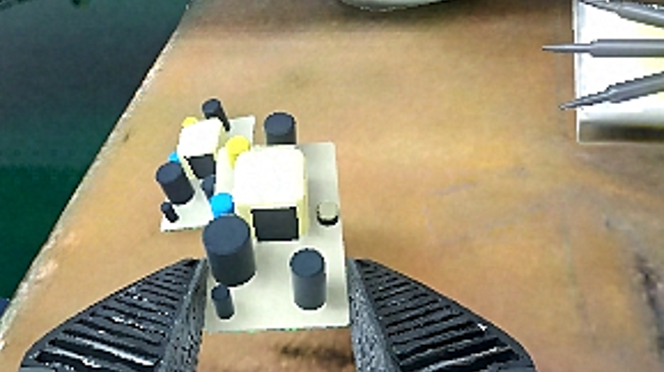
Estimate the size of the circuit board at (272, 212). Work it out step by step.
True size ≈ 5.6 cm
Edge pixels: (268, 116), (277, 330)
Size in the image = √((277 - 268)² + (330 - 116)²) = 214 px
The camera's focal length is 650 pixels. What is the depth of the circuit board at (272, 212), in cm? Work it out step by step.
Depth = focal length · true size / size in the image = 650 · 5.6 / 214 = 17.0 cm
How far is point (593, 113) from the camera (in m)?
0.22
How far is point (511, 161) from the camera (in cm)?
23.2
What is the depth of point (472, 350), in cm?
12.2
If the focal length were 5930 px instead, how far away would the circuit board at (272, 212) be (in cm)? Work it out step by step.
Depth = focal length · true size / size in the image = 5930 · 5.6 / 214 = 155.2 cm
